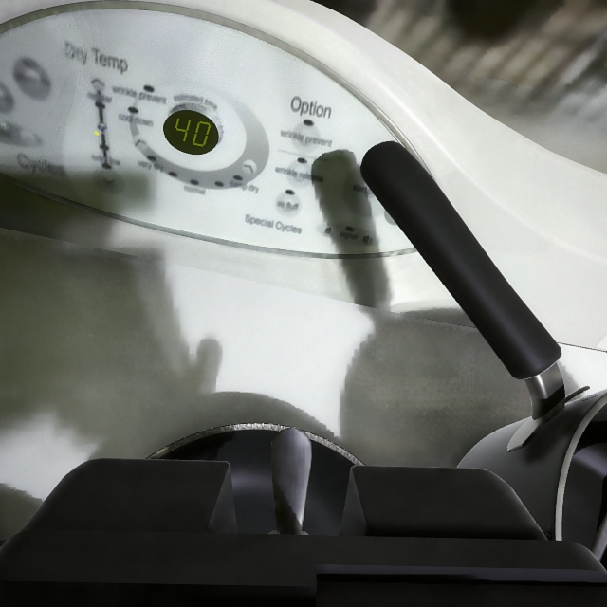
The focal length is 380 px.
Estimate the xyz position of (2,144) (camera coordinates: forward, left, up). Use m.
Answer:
(0.253, 0.202, 0.107)

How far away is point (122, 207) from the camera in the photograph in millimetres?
273

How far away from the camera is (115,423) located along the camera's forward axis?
0.240 metres

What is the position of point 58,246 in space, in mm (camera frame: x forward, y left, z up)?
(291, 189, 44)

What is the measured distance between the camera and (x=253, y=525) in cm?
22.3

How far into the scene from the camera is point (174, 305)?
0.928 feet

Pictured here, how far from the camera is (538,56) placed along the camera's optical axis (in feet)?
1.487

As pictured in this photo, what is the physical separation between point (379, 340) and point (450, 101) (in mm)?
177

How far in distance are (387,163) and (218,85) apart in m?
0.117

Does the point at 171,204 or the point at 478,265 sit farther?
the point at 171,204

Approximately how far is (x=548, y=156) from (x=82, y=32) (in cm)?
33.3

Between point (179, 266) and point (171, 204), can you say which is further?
point (179, 266)

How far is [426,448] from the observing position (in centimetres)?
26.2

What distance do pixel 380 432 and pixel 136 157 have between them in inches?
9.85

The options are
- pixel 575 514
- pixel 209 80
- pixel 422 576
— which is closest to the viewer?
pixel 422 576

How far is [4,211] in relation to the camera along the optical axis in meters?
0.283

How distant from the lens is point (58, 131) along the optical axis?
0.806ft

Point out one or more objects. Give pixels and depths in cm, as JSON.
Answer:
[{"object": "small silver spoon", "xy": [291, 443], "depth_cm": 15.3}]
